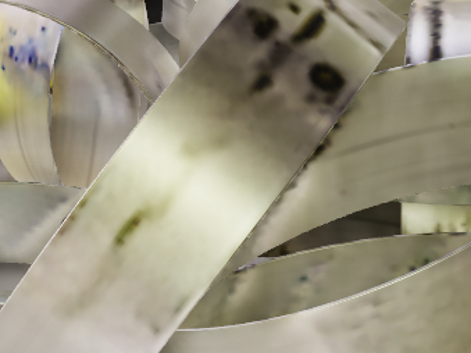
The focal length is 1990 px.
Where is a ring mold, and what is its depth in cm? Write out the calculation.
Location: (49, 341)
Edge pixels: (120, 144), (245, 240)
Span in the image = sqrt((245 - 120)^2 + (240 - 144)^2) = 158 px
Actual span ≈ 3.1 cm
Depth = focal length * actual span / span in the image = 1990 * 3.1 / 158 = 39.0 cm
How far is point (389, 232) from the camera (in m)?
0.619
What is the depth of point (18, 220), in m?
0.698
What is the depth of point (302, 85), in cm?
40.4
